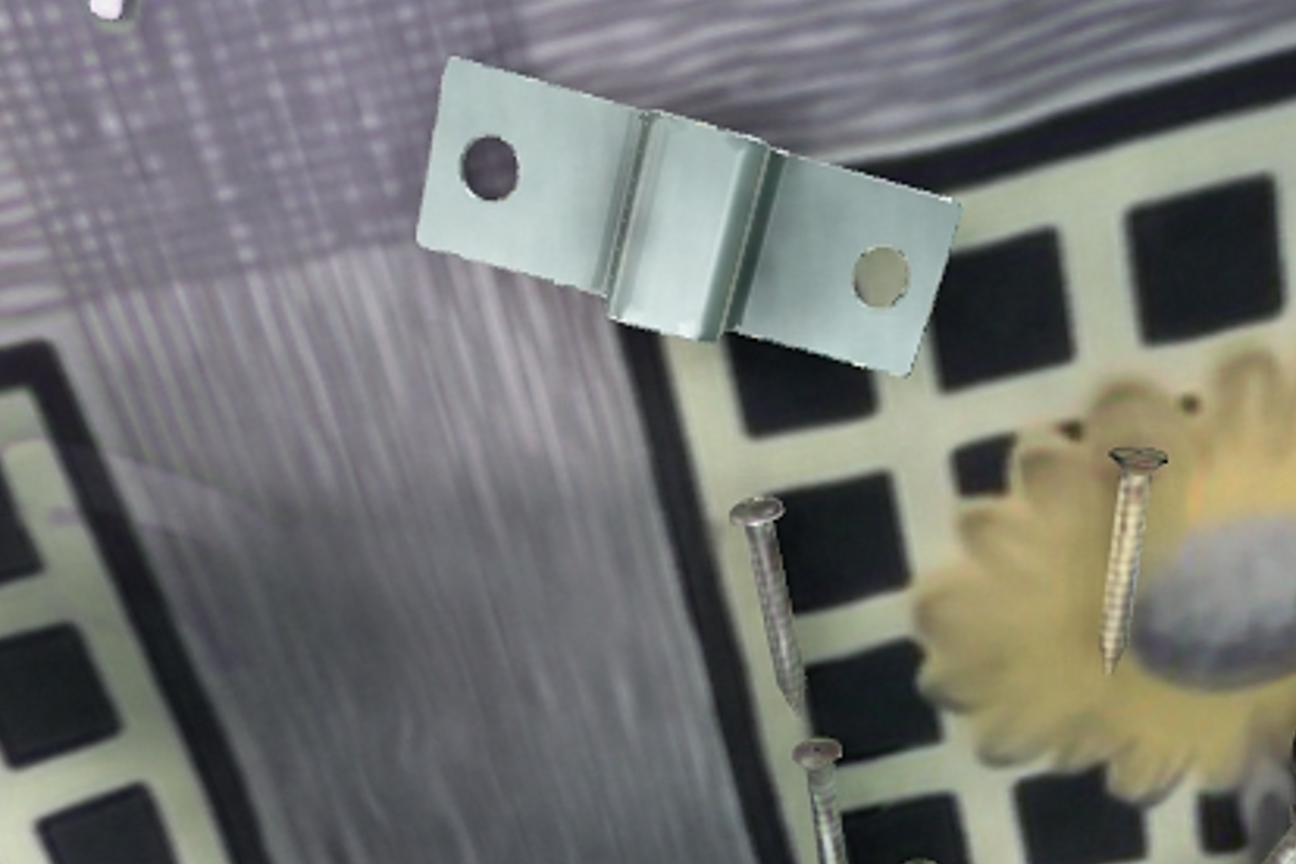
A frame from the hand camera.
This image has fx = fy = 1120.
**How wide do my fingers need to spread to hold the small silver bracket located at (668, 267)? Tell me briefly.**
Approximately 17 mm.

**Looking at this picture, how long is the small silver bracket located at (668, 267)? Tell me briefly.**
Roughly 49 mm.

